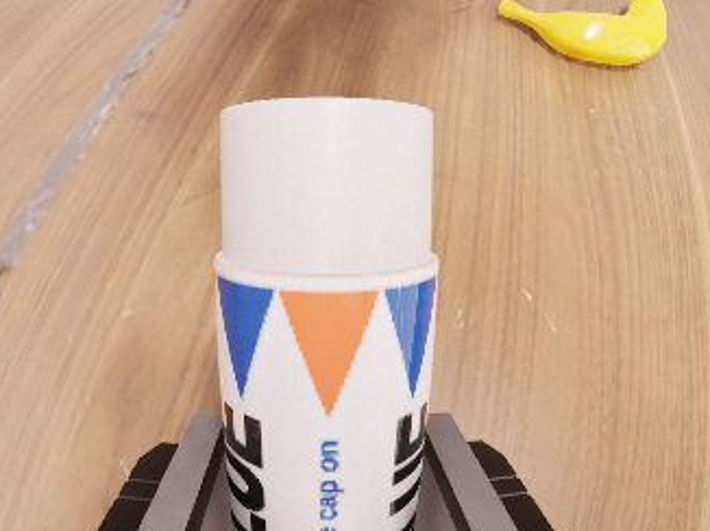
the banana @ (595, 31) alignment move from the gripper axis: 7.2 inches to the right, then 5.7 inches up
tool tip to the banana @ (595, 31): 12.6 inches
